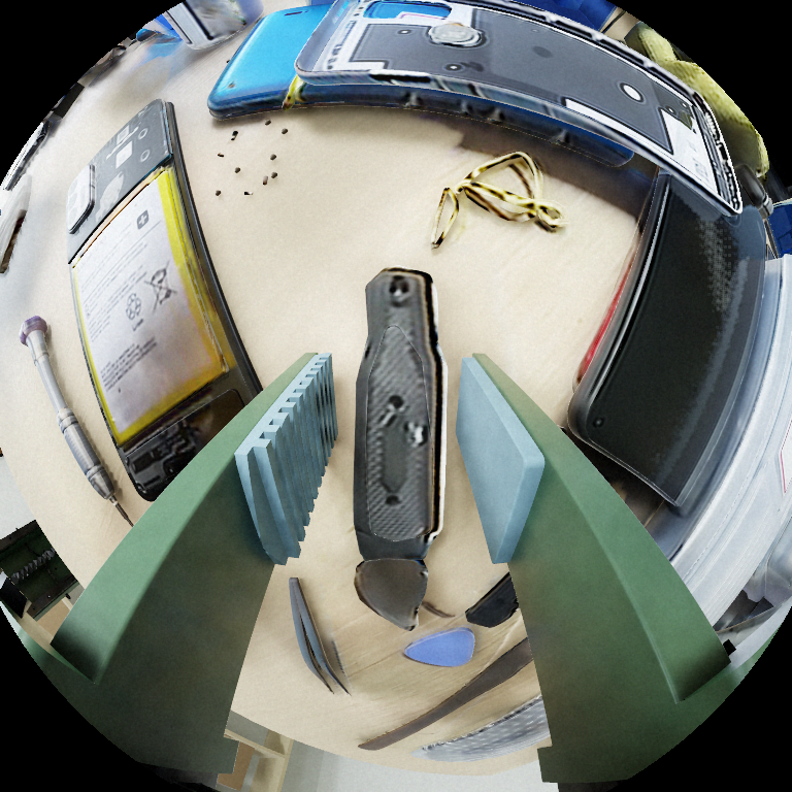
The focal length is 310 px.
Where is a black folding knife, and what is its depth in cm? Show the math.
Position in the image: (386, 472)
Opposite edges: (353, 446), (445, 449)
Size in the image = √((445 − 353)² + (449 − 446)²) = 92 px
Actual size ≈ 2.4 cm
Distance = focal length × actual size ÷ size in the image = 310 × 2.4 ÷ 92 = 8.1 cm
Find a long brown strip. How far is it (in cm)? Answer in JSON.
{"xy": [489, 678], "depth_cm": 10.6}
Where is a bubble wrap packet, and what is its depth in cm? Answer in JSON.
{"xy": [528, 718], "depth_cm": 10.7}
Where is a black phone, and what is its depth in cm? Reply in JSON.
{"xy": [677, 392], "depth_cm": 7.0}
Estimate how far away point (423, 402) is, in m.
0.079
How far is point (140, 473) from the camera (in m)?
0.084
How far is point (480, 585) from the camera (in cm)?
9.6
